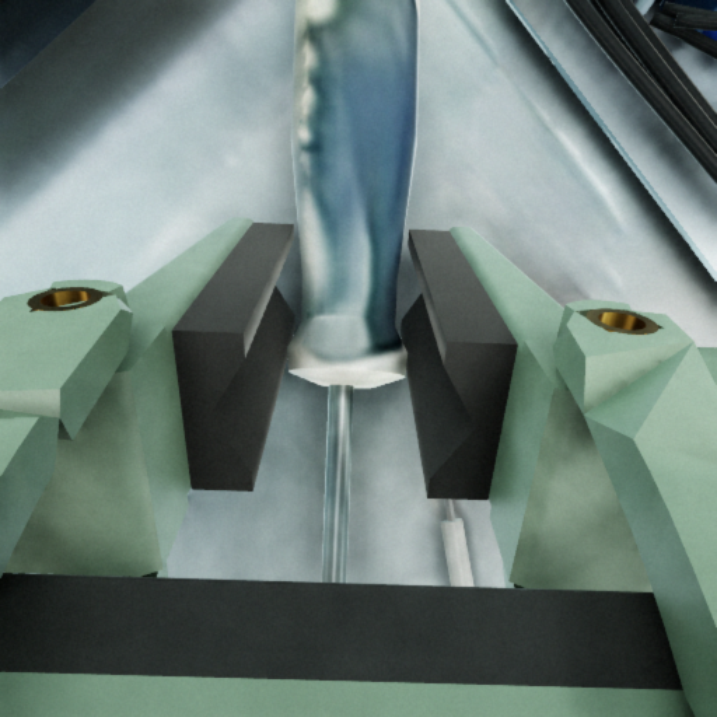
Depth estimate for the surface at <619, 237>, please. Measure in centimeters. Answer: approximately 12.4 cm
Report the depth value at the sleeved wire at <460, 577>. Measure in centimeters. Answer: approximately 10.9 cm
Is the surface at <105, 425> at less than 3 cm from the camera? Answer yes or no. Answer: no
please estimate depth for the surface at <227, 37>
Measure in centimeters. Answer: approximately 12.9 cm
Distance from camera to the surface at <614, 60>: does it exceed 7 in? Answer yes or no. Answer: no
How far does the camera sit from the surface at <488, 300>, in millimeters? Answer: approximately 69 mm
